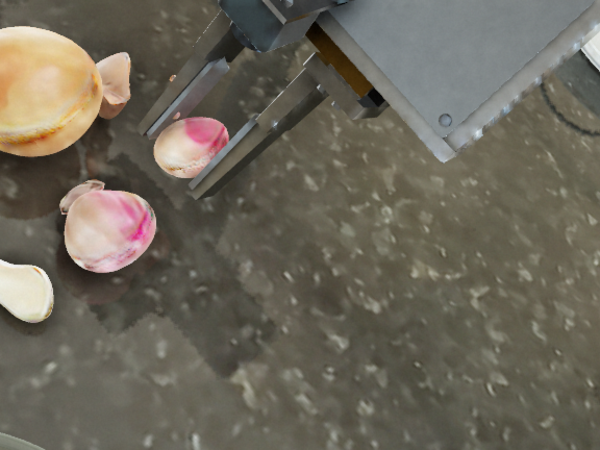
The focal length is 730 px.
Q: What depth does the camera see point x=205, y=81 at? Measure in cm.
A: 29.3 centimetres.
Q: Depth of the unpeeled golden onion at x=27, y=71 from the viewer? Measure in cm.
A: 28.5 centimetres.
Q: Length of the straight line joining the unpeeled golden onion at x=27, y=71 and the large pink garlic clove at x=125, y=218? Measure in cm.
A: 6.7 centimetres.
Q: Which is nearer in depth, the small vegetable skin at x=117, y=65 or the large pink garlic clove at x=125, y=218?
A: The large pink garlic clove.
